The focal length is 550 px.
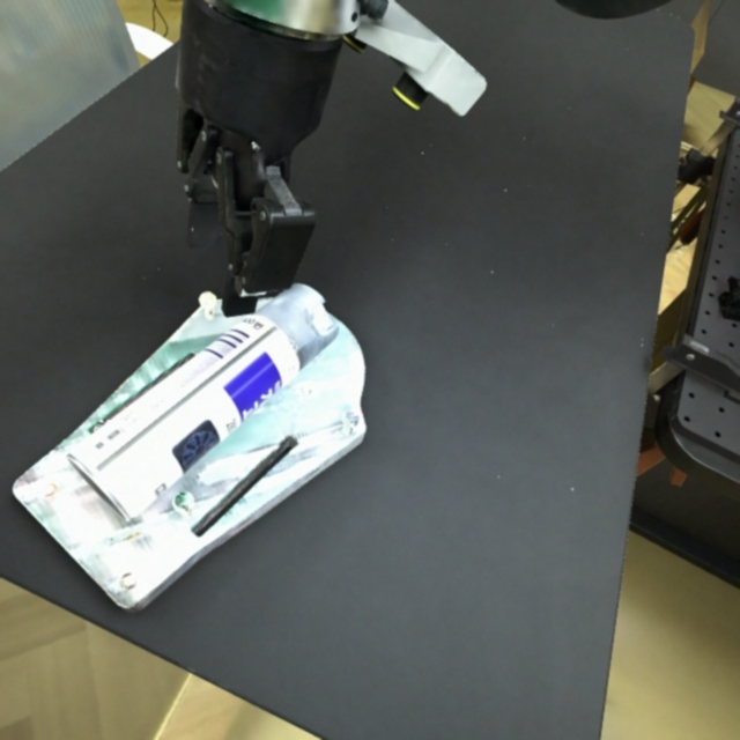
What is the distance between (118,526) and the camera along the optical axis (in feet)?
1.25

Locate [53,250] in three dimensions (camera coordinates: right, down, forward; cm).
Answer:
(-29.7, -11.3, 52.1)

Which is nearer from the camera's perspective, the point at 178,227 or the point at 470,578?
the point at 470,578

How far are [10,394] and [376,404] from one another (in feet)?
0.97

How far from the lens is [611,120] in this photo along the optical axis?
80.8 cm

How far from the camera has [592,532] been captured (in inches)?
18.01

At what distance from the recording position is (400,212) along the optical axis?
2.062ft

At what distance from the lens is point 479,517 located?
44.8 cm

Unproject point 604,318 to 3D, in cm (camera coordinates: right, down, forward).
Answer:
(25.0, -5.5, 59.1)

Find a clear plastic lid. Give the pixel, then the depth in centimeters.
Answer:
(315, 325), 43.3 centimeters

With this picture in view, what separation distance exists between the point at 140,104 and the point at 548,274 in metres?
0.52

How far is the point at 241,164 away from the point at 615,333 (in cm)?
44.3

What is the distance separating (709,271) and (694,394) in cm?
18.6

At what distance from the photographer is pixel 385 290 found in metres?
0.56

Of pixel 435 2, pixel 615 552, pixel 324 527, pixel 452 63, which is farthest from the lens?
pixel 435 2

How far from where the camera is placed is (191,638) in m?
0.37

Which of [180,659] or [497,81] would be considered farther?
[497,81]

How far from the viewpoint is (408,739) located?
0.36 m
